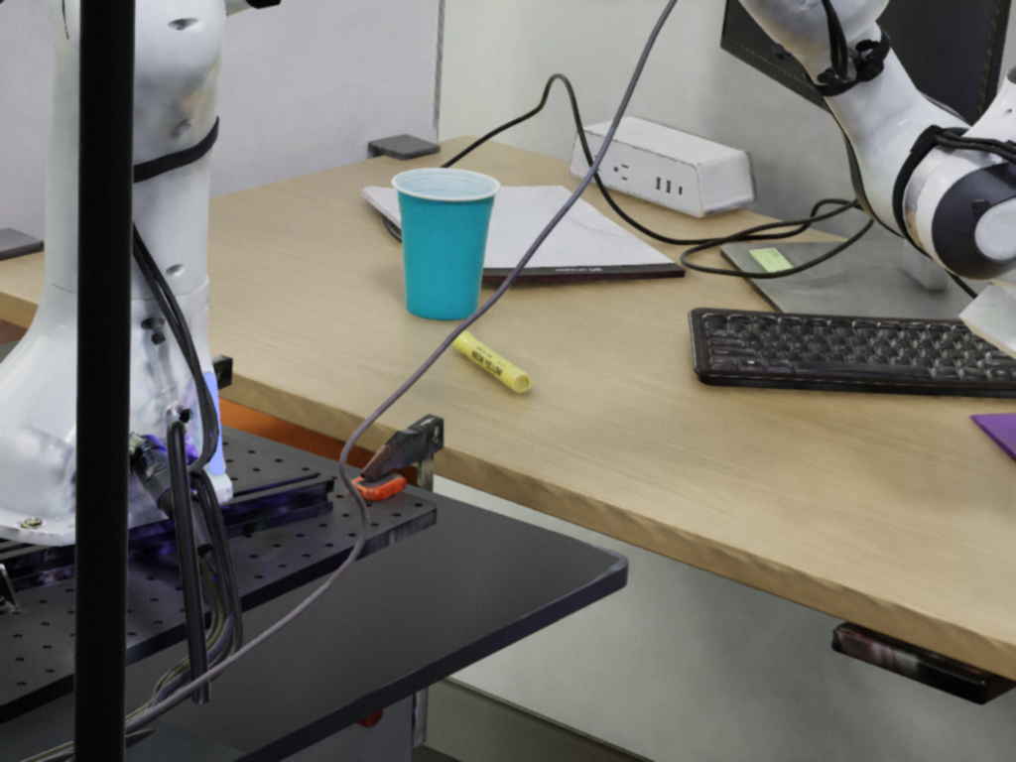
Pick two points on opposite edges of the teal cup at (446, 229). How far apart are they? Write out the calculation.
Actual size ≈ 14.1 cm
Opposite edges: (446, 168), (446, 320)
Apparent size = 320 - 168 = 152 px
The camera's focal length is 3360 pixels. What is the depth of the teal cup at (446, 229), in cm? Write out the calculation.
Distance from the camera = focal length × actual size / apparent size = 3360 × 14.1 / 152 = 311.7 cm
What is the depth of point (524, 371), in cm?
284.6
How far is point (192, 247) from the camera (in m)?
2.252
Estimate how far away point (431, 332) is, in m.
2.931
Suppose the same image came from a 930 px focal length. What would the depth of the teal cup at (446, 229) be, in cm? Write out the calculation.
Distance from the camera = focal length × actual size / apparent size = 930 × 14.1 / 152 = 86.3 cm
